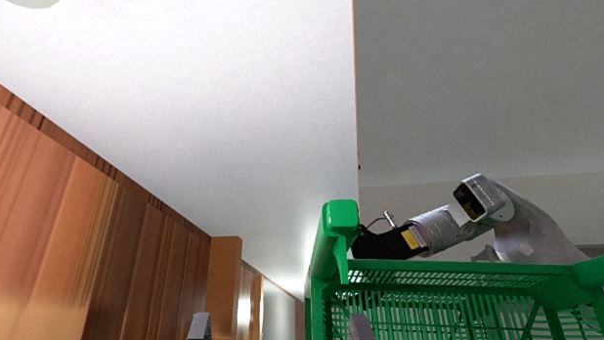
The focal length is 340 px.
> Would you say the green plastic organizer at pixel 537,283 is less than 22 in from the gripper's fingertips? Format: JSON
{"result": true}
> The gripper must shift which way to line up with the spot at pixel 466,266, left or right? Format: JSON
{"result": "right"}
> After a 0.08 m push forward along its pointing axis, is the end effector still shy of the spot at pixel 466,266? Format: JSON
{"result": true}
